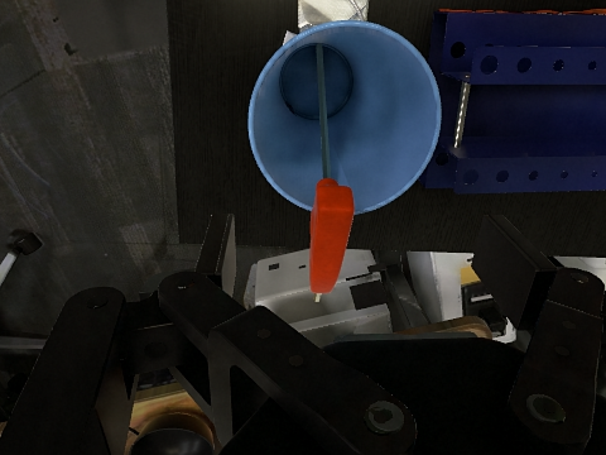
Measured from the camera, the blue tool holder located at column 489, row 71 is 29.4 centimetres away.
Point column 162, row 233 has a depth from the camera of 142.1 centimetres.
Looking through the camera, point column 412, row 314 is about 125.1 centimetres away.
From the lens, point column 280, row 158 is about 23.9 centimetres away.
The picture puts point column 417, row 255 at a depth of 130.4 centimetres.
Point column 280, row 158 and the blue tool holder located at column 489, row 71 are 16.7 centimetres apart.
